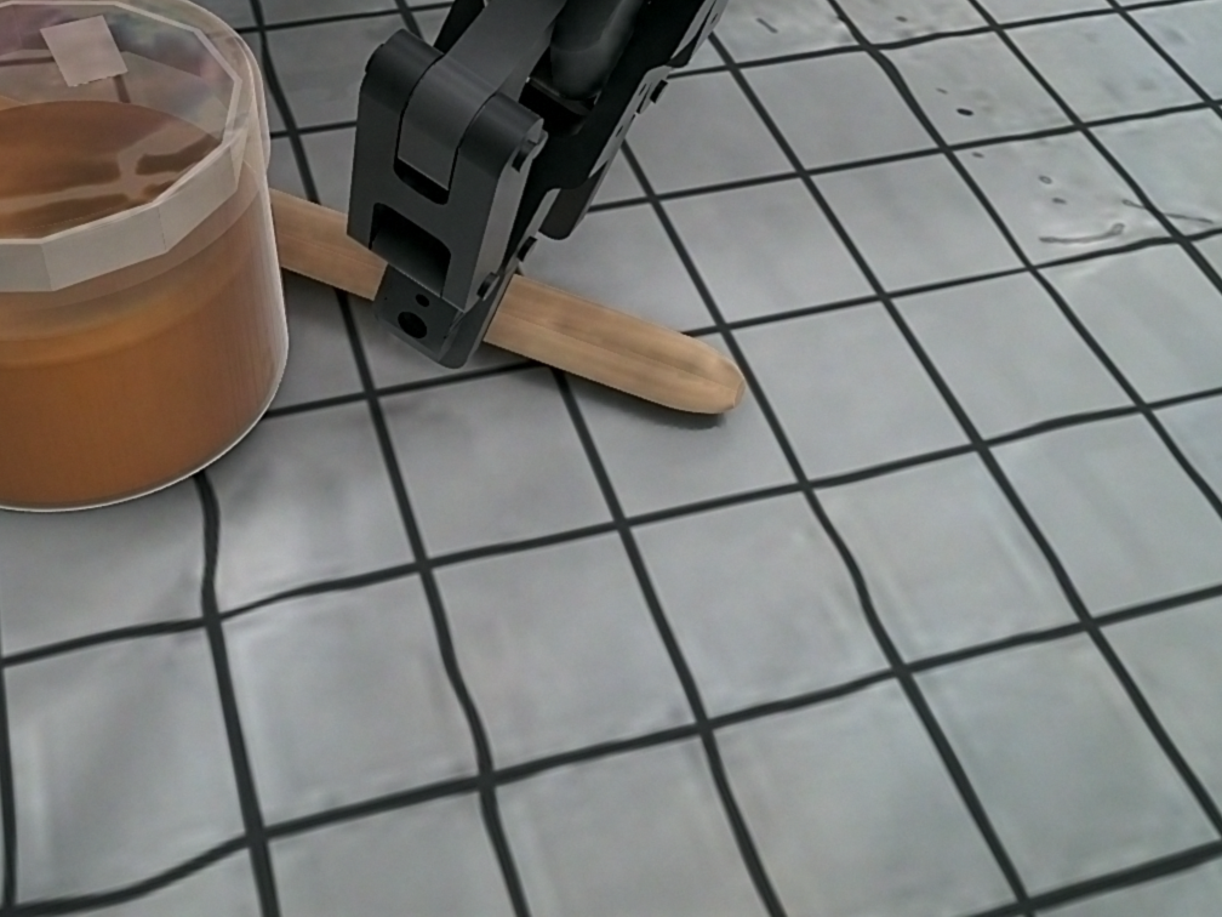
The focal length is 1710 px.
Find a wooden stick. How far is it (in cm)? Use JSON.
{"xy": [641, 348], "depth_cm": 34.4}
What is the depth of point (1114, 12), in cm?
47.6
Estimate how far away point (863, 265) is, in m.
0.390
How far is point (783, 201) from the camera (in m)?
0.405
